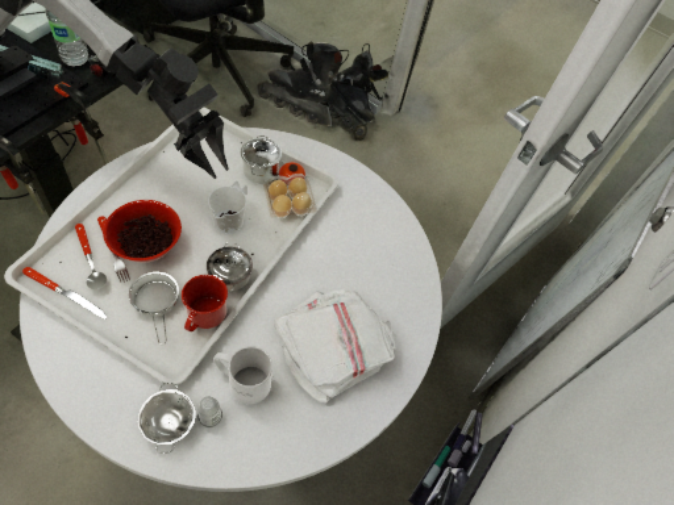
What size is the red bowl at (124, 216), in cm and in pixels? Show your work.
Real size ~ 16.3 cm
Opposite edges: (102, 231), (181, 231)
Size in pixels = 181 - 102 = 79 px
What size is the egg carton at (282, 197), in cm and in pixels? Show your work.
Real size ~ 10.7 cm
Opposite edges: (267, 201), (311, 190)
Size in pixels = sqrt((311 - 267)**2 + (201 - 190)**2) = 45 px
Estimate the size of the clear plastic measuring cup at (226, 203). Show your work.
Real size ~ 10.5 cm
Opposite edges: (223, 232), (228, 186)
Size in pixels = sqrt((228 - 223)**2 + (232 - 186)**2) = 46 px
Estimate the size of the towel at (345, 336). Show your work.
Real size ~ 18.6 cm
Opposite edges: (300, 357), (381, 320)
Size in pixels = sqrt((381 - 300)**2 + (357 - 320)**2) = 89 px
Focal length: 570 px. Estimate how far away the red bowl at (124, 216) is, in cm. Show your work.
Depth = focal length * real size / size in pixels = 570 * 16.3 / 79 = 117.6 cm
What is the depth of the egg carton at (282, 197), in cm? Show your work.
Depth = focal length * real size / size in pixels = 570 * 10.7 / 45 = 135.5 cm
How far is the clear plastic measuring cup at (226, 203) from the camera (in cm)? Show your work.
Depth = focal length * real size / size in pixels = 570 * 10.5 / 46 = 130.1 cm
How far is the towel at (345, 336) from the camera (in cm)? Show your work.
Depth = focal length * real size / size in pixels = 570 * 18.6 / 89 = 119.1 cm
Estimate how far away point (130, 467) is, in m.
1.030
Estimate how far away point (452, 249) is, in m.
2.298
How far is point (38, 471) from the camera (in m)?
1.663
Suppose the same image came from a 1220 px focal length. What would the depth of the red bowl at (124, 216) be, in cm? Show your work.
Depth = focal length * real size / size in pixels = 1220 * 16.3 / 79 = 251.7 cm
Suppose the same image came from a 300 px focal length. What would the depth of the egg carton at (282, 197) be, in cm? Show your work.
Depth = focal length * real size / size in pixels = 300 * 10.7 / 45 = 71.3 cm
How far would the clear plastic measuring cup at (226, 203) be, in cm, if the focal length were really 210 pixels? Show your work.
Depth = focal length * real size / size in pixels = 210 * 10.5 / 46 = 47.9 cm
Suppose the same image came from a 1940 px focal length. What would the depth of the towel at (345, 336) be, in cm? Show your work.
Depth = focal length * real size / size in pixels = 1940 * 18.6 / 89 = 405.4 cm
